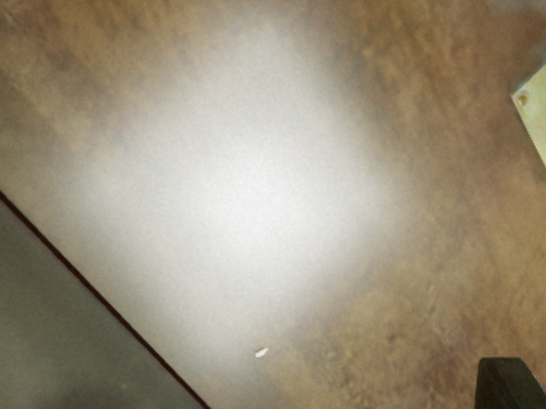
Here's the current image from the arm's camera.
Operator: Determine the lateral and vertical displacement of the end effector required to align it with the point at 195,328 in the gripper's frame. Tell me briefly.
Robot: Move 0.3 in to the left and 6.0 in down.
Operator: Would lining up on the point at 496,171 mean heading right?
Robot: Yes
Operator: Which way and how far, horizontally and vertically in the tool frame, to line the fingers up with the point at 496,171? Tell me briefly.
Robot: Move 7.2 in to the right and 3.6 in down.
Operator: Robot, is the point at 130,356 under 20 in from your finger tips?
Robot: Yes
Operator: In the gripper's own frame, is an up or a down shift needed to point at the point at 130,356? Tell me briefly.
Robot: Move the gripper down.
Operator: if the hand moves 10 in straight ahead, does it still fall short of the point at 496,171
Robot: Yes
